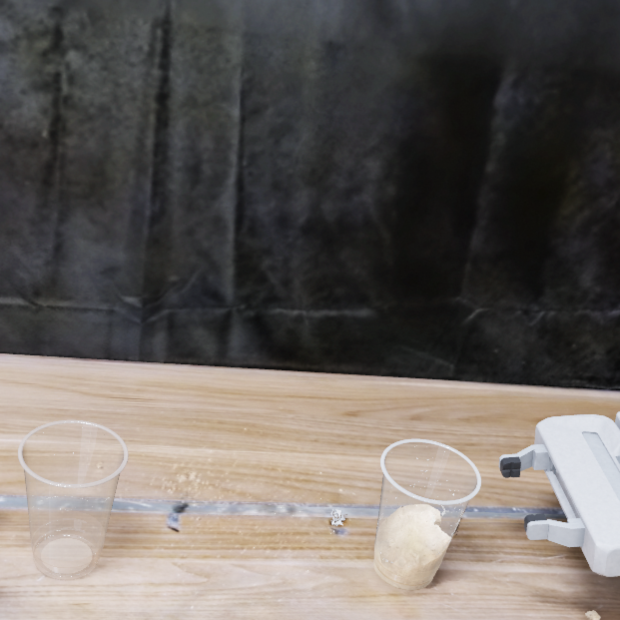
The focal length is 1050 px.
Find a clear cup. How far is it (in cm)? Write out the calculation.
Location: (438, 480)
Edges: (421, 587), (433, 441)
Apparent size = sqrt((433 - 421)^2 + (587 - 441)^2) = 146 px
Physical size: about 14.0 cm
Distance = focal length * physical size / apparent size = 1050 * 14.0 / 146 = 100.7 cm
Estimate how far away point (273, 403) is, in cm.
124.7
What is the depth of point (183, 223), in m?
1.197
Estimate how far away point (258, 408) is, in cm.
123.3
